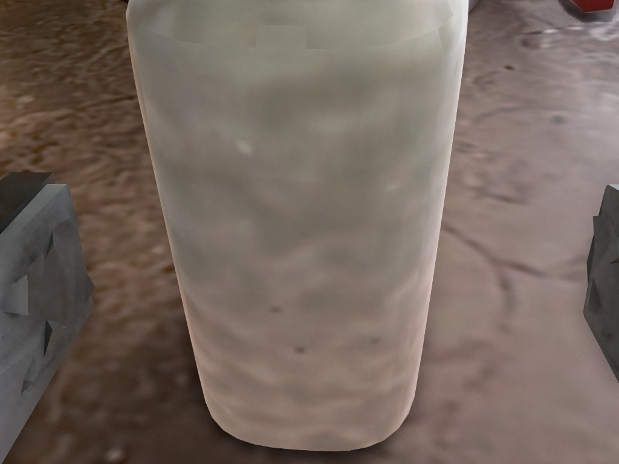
Taking the surface at (536, 459) as the reference, the surface at (575, 64) is farther away by six centimetres.
Depth comparison of the white nozzle bottle seen at (332, 287) and the surface at (95, 296): the farther is the surface at (95, 296).
The distance from the camera to the surface at (115, 163) is twelve centimetres.
Relative to the camera, the surface at (491, 177) sits at a depth of eleven centimetres.
The surface at (311, 280) is at a depth of six centimetres.
The distance separating the surface at (536, 459) and the white nozzle bottle seen at (332, 287) is roughly four centimetres.
